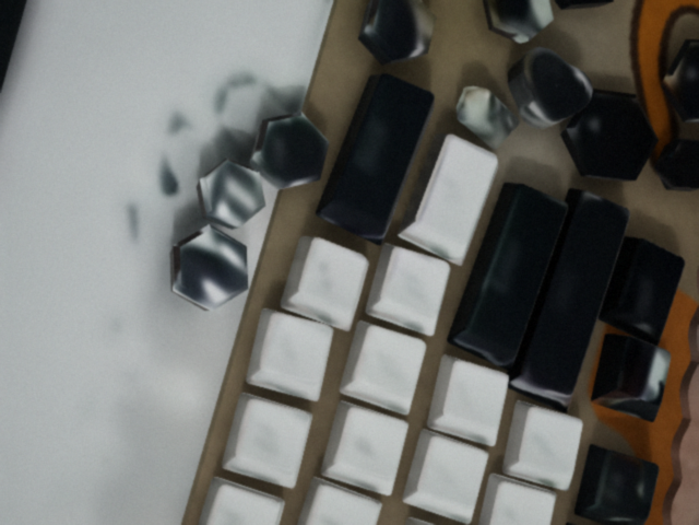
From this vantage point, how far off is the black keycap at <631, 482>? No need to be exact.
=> Roughly 39 cm.
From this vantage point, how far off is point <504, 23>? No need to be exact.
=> Roughly 41 cm.
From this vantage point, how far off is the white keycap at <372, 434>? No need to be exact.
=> Roughly 38 cm.
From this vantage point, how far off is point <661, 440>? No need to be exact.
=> Roughly 41 cm.
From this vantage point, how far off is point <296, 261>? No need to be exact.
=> Roughly 38 cm.
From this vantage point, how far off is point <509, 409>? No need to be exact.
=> Roughly 40 cm.
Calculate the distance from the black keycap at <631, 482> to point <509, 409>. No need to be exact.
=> Roughly 3 cm in a straight line.
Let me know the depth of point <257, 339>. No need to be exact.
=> 38 cm, roughly.
